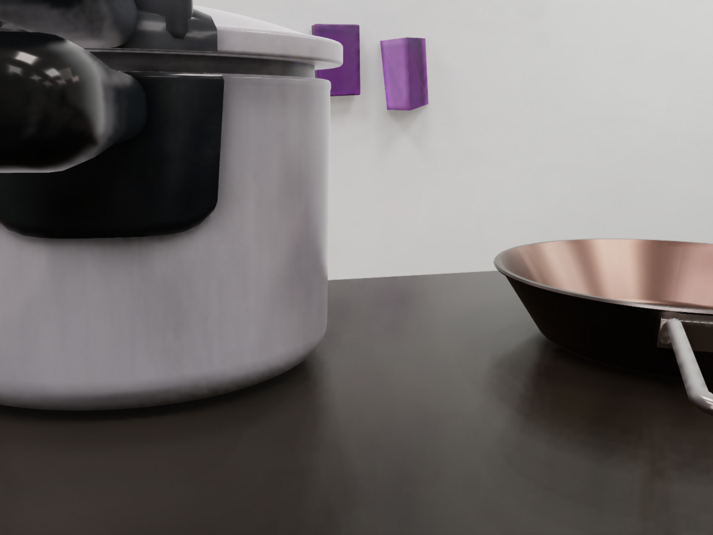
proximity winner the surface at (317, 113) vs the surface at (472, 305):
the surface at (317, 113)
proximity winner the surface at (441, 468) vs the surface at (467, 371):
the surface at (441, 468)
proximity winner the pan at (589, 319) vs the surface at (166, 275):
the surface at (166, 275)
proximity winner the surface at (27, 98) vs the surface at (54, 253):
the surface at (27, 98)
distance between the surface at (472, 305) and the pan at (589, 319):
9.0 centimeters
range the surface at (27, 98) to the surface at (54, 253):
11.3 centimeters
est. distance the surface at (317, 113) to the surface at (441, 468):
9.9 centimeters
